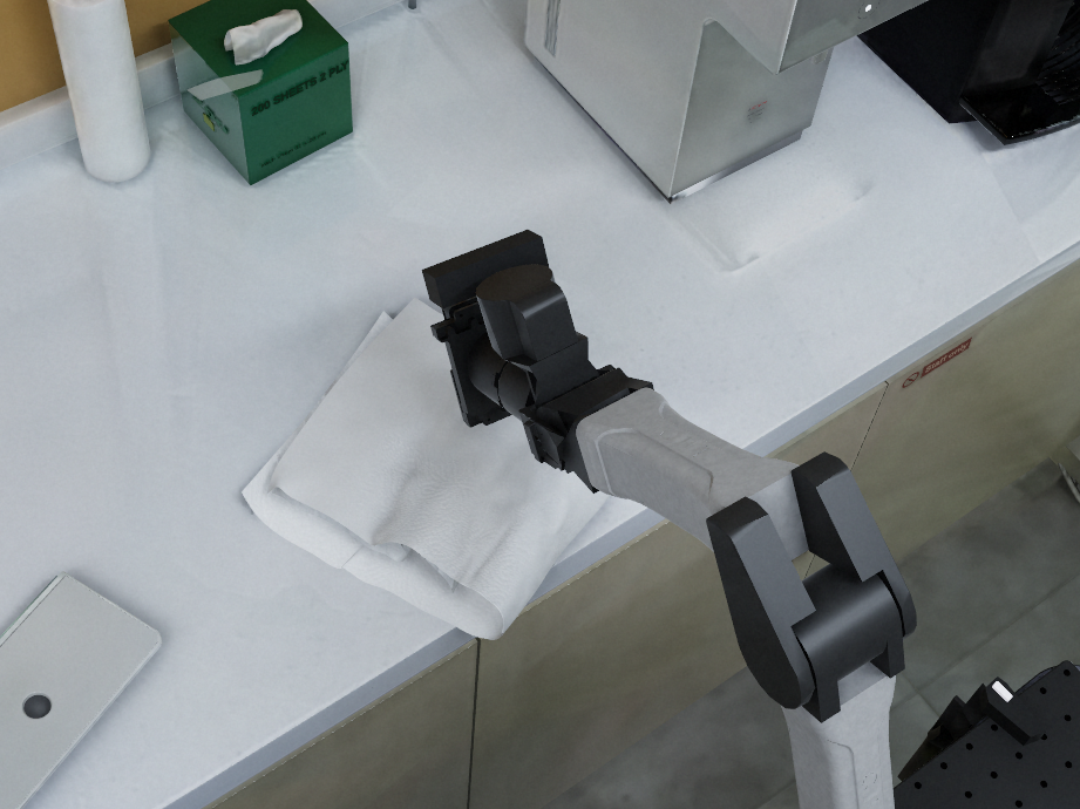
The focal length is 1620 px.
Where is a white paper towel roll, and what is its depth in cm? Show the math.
Position in the image: (95, 109)
Endpoints: (64, 75), (135, 62)
Apparent size = √((135 - 64)² + (75 - 62)²) = 72 px
Actual size ≈ 5.9 cm
Depth = focal length × actual size / apparent size = 1620 × 5.9 / 72 = 132.8 cm
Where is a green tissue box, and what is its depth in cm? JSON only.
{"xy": [287, 108], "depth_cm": 144.5}
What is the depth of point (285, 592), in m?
1.27
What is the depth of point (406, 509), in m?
1.29
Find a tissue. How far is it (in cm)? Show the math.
Position in the image: (278, 26)
Endpoints: (227, 50), (302, 22)
Apparent size = √((302 - 227)² + (50 - 22)²) = 80 px
Actual size ≈ 7.0 cm
Depth = focal length × actual size / apparent size = 1620 × 7.0 / 80 = 141.8 cm
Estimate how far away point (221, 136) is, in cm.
147.9
